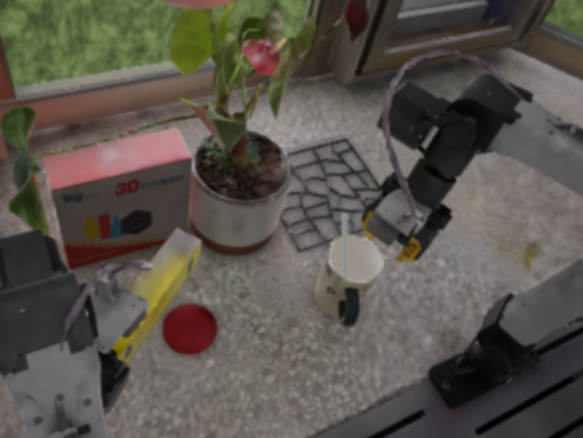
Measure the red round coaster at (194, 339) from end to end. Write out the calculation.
Real size: about 8.8 cm
Edges: (161, 329), (217, 329)
Size in the image = 217 - 161 = 56 px
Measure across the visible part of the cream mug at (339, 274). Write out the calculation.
Real size: about 8.3 cm
Edges: (321, 266), (370, 289)
Size in the image = sqrt((370 - 321)^2 + (289 - 266)^2) = 54 px
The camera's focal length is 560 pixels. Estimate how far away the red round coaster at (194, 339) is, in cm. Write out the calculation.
Distance from the camera = focal length * real size / size in the image = 560 * 8.8 / 56 = 88.0 cm
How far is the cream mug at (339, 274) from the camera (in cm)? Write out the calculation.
Distance from the camera = focal length * real size / size in the image = 560 * 8.3 / 54 = 86.1 cm
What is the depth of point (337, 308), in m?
0.917
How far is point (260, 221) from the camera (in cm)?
92.6
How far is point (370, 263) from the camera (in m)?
0.918
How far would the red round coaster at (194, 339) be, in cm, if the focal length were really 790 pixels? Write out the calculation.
Distance from the camera = focal length * real size / size in the image = 790 * 8.8 / 56 = 124.1 cm
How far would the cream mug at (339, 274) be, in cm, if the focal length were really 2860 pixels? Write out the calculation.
Distance from the camera = focal length * real size / size in the image = 2860 * 8.3 / 54 = 439.6 cm
